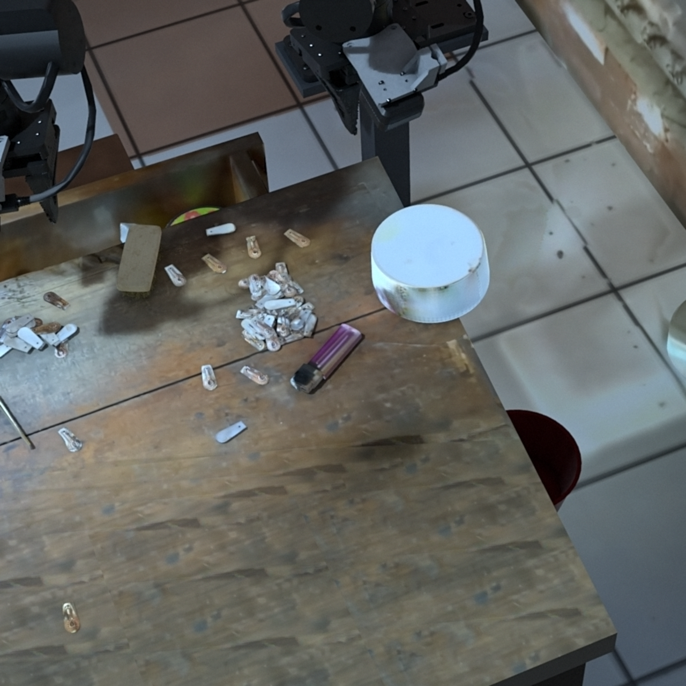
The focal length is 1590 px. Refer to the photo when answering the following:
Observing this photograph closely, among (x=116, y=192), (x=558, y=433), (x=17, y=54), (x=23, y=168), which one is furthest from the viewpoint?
(x=558, y=433)

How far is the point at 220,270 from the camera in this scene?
4.818ft

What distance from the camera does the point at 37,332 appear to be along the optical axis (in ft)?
4.68

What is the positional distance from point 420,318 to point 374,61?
9.93 inches

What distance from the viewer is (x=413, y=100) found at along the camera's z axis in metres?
1.27

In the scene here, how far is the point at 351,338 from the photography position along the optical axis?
1403 mm

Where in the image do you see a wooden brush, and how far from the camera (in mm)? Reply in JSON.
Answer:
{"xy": [142, 275], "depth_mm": 1439}

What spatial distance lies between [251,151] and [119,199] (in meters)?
0.14

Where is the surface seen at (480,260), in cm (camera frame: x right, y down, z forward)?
(12.2, -7.3, 140.8)

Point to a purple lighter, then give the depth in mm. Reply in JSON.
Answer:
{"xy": [336, 352], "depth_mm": 1394}

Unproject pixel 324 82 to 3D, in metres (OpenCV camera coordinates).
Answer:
(-0.016, -0.223, 1.360)

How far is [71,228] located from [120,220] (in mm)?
52

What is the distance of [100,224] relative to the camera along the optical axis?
64.92 inches

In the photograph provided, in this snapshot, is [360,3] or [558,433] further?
[558,433]

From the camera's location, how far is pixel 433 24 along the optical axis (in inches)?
65.27

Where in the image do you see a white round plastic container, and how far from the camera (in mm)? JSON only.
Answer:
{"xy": [426, 277], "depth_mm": 1398}

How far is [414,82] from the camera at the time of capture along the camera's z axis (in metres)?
1.26

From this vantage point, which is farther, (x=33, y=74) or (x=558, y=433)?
(x=558, y=433)

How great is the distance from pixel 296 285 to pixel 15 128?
31.1 cm

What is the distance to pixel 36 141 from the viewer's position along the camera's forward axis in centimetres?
125.9
